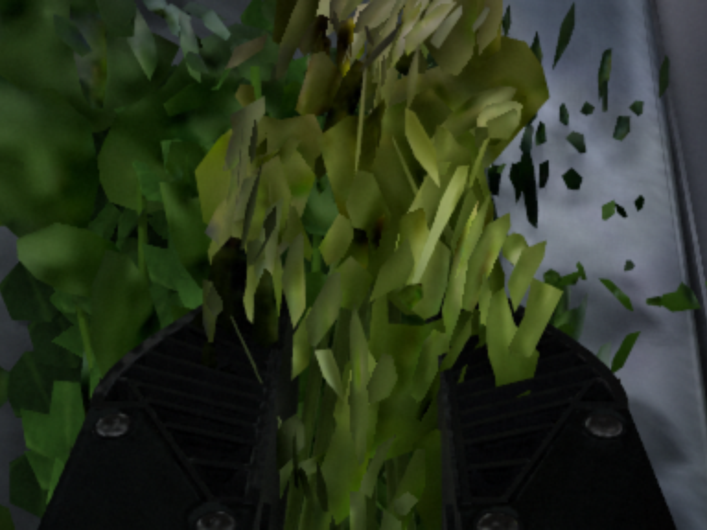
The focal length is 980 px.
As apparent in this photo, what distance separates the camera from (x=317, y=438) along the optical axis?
16.6cm

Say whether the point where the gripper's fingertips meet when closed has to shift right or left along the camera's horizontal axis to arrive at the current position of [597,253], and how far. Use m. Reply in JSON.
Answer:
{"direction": "right", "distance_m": 0.059}

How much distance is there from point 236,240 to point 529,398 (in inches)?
1.88

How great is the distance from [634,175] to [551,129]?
0.02 meters

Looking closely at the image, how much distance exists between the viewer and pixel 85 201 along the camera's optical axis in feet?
0.82

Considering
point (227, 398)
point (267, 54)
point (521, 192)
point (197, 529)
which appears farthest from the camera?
point (521, 192)

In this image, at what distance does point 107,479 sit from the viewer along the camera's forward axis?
11.7 cm

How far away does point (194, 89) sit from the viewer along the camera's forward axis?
256 millimetres

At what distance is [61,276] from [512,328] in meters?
0.14

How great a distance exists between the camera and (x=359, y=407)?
133 mm

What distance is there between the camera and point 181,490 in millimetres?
115

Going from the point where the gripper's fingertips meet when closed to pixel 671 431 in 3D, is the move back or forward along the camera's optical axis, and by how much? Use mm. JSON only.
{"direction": "forward", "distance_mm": 67}

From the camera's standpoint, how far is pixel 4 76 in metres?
0.25

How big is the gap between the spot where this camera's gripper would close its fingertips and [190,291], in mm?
82

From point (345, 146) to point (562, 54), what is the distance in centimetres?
11.8

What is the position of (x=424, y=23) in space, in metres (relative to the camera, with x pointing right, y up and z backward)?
(0.011, 0.038, -0.153)

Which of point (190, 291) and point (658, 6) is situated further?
point (658, 6)

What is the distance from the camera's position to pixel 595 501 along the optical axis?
11.2cm

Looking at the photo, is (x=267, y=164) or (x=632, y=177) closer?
(x=267, y=164)

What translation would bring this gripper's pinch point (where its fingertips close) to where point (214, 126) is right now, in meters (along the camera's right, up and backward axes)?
(-0.038, 0.047, -0.087)

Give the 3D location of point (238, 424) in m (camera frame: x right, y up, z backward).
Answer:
(-0.015, -0.020, -0.126)

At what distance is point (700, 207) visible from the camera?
296 mm

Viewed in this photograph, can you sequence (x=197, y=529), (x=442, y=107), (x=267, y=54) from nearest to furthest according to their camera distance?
(x=197, y=529) < (x=442, y=107) < (x=267, y=54)

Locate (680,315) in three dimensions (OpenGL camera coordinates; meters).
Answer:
(0.081, -0.013, -0.242)

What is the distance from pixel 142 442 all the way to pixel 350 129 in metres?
0.06

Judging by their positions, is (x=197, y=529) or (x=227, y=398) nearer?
(x=197, y=529)

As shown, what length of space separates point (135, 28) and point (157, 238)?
6.8 cm
